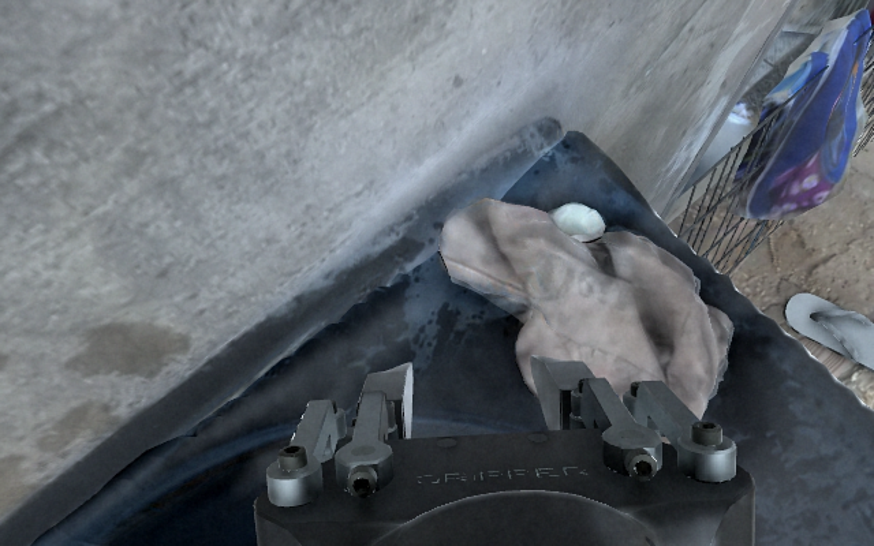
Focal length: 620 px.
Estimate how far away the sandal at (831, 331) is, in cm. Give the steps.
Physical size ≈ 8.0 cm
Edges: (824, 346), (844, 309)
Apparent size = √((844 − 824)² + (346 − 309)²) = 42 px
Distance from the camera = focal length × physical size ÷ apparent size = 620 × 8.0 ÷ 42 = 118.1 cm
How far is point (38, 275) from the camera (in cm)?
19.0
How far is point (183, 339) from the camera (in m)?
0.273
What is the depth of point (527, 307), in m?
0.321
